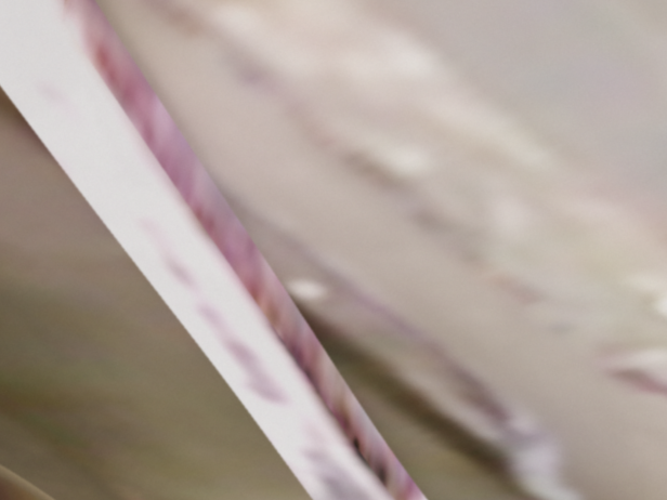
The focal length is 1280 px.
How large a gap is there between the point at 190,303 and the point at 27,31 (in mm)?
43

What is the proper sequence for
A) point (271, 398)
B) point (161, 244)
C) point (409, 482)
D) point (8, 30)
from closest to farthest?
point (8, 30), point (161, 244), point (271, 398), point (409, 482)

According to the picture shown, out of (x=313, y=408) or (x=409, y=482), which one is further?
(x=409, y=482)

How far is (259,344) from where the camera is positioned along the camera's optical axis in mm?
154

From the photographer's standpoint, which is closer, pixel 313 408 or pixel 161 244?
pixel 161 244

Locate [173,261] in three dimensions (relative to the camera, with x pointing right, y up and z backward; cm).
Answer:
(-1.8, -0.1, -14.3)

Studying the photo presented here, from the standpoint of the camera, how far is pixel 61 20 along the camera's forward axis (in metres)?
0.12

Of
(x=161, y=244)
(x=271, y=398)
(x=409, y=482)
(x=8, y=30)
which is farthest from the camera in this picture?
(x=409, y=482)

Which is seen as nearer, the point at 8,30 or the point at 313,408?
the point at 8,30

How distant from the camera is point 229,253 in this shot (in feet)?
0.47

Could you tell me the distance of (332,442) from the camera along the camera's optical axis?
0.558 feet

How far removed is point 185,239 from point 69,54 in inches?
1.09

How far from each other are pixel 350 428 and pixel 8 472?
0.183 ft

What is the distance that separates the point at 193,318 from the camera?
152mm

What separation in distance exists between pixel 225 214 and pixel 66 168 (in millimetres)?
19

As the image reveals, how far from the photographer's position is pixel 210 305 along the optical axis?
0.489ft

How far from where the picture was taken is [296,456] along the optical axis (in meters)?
0.17

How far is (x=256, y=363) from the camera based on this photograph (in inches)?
6.20

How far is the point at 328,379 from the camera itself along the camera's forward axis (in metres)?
0.16

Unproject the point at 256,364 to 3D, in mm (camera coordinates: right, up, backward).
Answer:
(-10, -14, -158)

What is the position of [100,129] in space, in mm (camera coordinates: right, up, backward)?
(-23, 12, -127)
